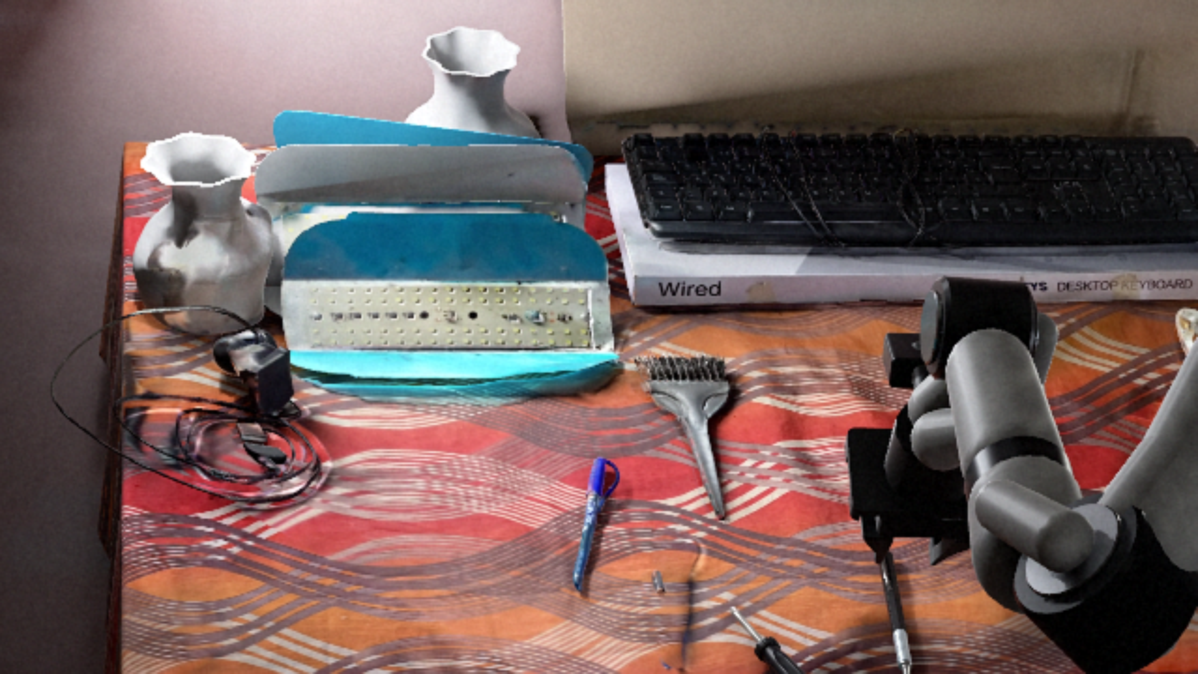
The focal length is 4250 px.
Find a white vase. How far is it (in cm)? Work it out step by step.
Position in the image: (188, 264)
Opposite edges: (146, 222), (273, 233)
Span in the image = √((273 - 146)² + (233 - 222)²) = 127 px
Actual span ≈ 9.4 cm
Depth = focal length · actual span / span in the image = 4250 · 9.4 / 127 = 314.6 cm
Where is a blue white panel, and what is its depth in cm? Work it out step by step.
Position in the image: (377, 283)
Opposite edges: (280, 294), (609, 294)
Span in the image = 609 - 280 = 329 px
Actual span ≈ 24.1 cm
Depth = focal length · actual span / span in the image = 4250 · 24.1 / 329 = 311.3 cm
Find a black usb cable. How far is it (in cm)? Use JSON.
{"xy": [272, 454], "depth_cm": 295.4}
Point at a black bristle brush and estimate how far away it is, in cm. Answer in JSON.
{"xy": [693, 395], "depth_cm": 304.8}
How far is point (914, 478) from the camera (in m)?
2.71
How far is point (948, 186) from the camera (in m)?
3.24
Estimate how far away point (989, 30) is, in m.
3.32
